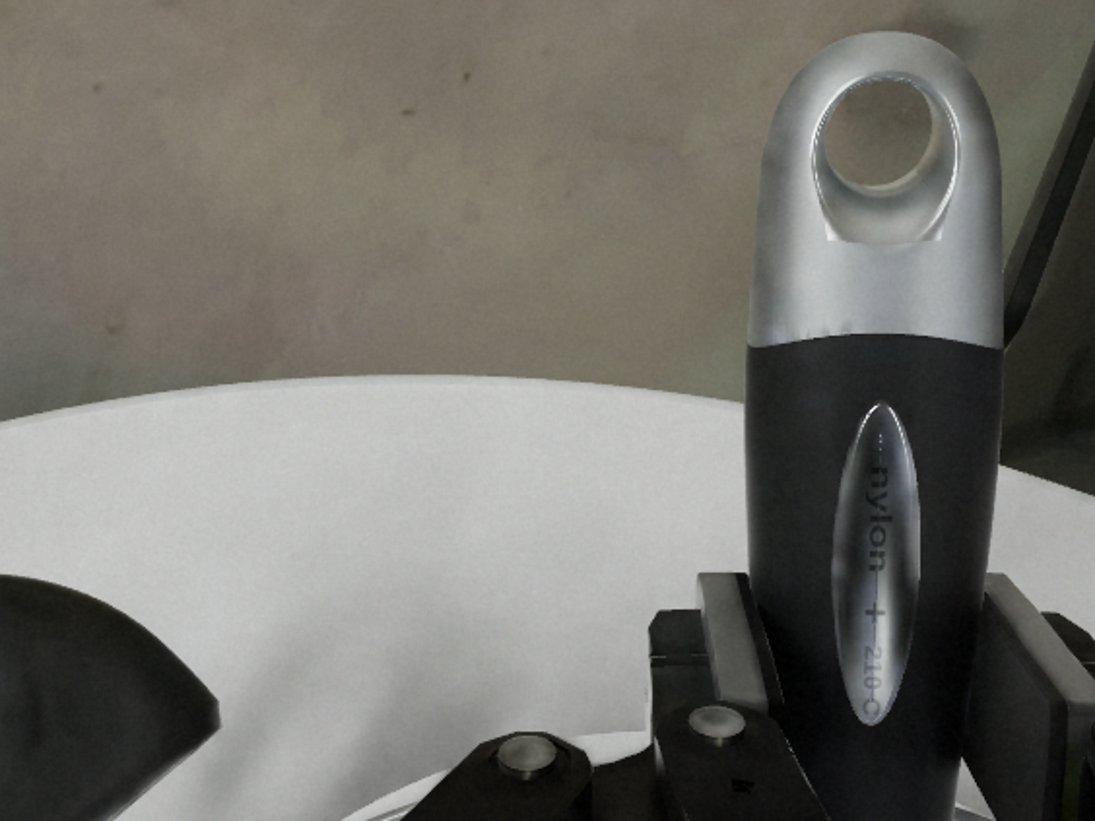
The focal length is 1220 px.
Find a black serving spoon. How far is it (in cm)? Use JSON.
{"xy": [895, 486], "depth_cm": 13.5}
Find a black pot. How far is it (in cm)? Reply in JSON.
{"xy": [90, 759], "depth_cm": 18.1}
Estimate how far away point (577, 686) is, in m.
0.281
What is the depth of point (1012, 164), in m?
1.050
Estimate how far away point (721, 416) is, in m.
0.290
